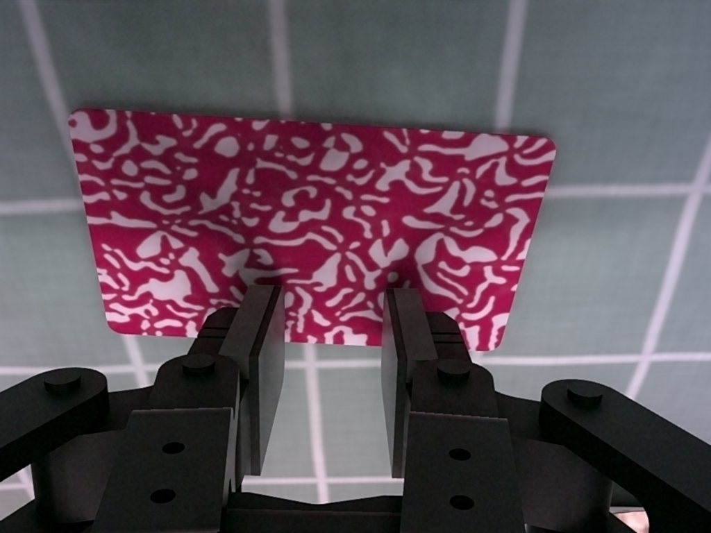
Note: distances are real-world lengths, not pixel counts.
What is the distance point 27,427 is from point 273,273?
0.067 metres

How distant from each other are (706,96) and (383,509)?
93mm

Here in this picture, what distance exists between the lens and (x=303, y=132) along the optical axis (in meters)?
0.136

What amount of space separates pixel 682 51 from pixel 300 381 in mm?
107

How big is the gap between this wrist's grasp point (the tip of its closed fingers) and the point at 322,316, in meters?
0.012

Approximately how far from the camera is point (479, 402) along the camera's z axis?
109 millimetres

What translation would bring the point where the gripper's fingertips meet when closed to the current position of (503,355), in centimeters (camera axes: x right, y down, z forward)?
(3.8, 0.5, 2.2)

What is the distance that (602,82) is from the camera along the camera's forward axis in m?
0.132

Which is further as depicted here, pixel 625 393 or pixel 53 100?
pixel 625 393

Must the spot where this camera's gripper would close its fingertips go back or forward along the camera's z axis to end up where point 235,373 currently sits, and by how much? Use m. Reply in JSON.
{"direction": "back", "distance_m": 0.040}

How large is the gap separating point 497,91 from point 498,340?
61 mm

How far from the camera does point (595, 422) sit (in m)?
0.105

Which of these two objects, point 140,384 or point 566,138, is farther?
point 140,384

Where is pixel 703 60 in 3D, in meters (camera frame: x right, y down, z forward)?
(0.058, -0.034, 0.130)

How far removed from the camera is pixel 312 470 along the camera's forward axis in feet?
0.683

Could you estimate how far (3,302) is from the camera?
16.5 centimetres

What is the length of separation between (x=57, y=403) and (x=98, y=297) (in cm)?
6.2

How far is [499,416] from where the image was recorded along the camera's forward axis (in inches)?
4.56

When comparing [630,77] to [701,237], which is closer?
[630,77]

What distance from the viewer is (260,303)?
146 millimetres

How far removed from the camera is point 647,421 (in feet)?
0.346

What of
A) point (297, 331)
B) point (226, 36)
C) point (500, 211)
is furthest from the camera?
point (297, 331)

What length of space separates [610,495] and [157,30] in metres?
0.101

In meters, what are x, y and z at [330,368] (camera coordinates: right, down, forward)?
(-0.006, 0.024, 0.181)

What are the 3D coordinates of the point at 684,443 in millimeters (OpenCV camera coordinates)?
(43, 23, 100)

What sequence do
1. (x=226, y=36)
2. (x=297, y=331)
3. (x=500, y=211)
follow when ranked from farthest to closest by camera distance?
1. (x=297, y=331)
2. (x=500, y=211)
3. (x=226, y=36)

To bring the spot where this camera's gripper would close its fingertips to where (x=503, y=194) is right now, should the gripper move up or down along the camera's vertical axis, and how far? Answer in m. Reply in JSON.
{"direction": "up", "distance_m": 0.029}
